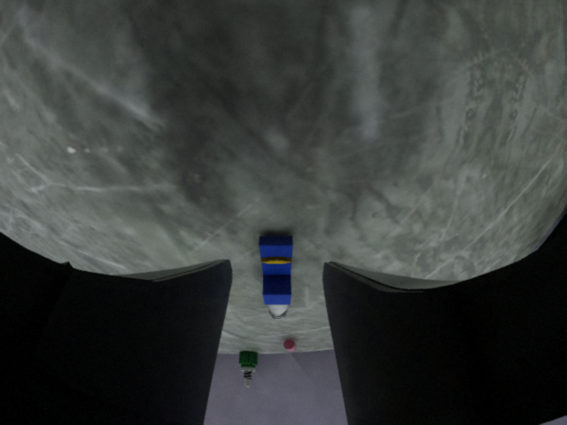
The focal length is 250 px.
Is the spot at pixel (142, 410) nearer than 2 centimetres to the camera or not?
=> no
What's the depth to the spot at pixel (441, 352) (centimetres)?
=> 2.1 centimetres
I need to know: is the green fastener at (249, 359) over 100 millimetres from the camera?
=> yes
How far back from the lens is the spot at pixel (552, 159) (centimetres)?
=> 7.9 centimetres
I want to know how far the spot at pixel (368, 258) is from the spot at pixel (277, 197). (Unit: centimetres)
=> 7.4 centimetres
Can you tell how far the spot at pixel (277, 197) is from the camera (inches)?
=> 4.1 inches
